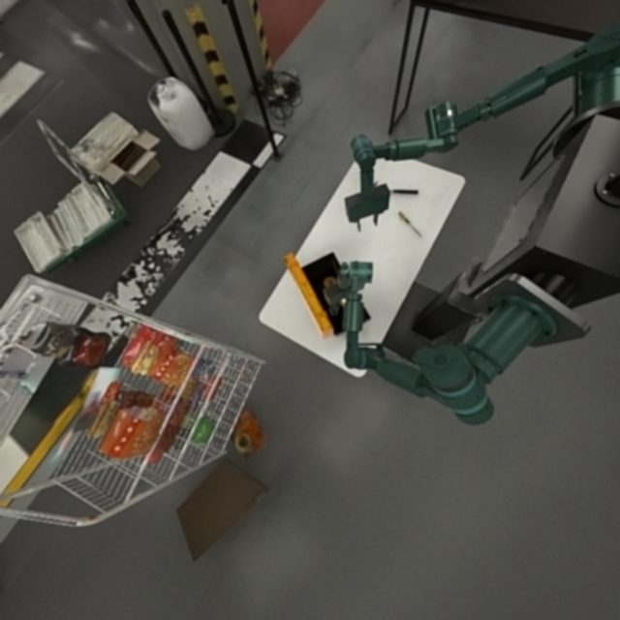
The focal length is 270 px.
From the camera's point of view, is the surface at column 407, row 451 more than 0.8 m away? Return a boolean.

true

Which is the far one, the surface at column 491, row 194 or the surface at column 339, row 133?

the surface at column 339, row 133

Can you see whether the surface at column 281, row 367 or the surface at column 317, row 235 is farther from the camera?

the surface at column 281, row 367

